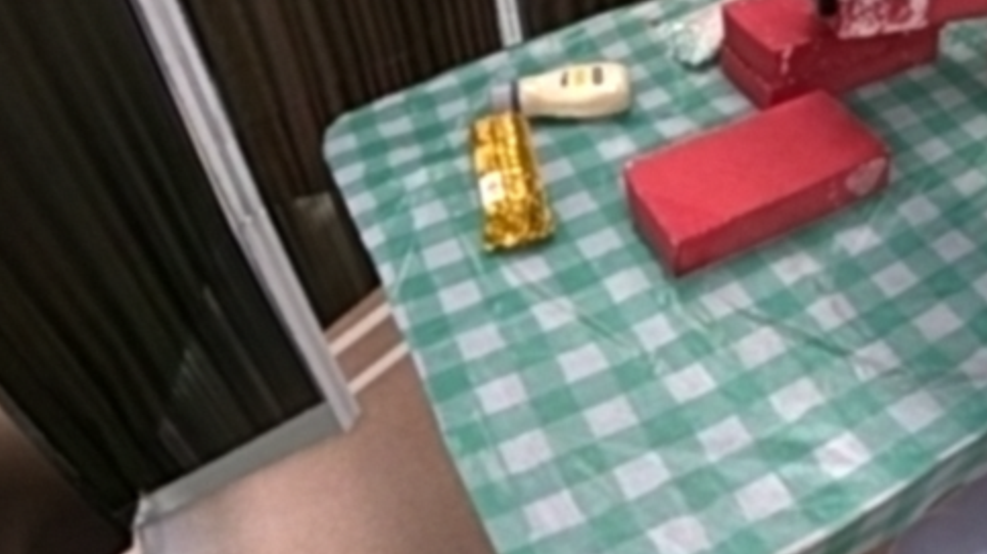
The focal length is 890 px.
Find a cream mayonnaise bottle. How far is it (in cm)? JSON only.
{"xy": [595, 97], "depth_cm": 93.6}
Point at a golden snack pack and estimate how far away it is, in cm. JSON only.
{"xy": [513, 205], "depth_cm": 82.3}
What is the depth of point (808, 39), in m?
0.834
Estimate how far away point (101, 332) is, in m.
1.268
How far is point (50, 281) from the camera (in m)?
1.187
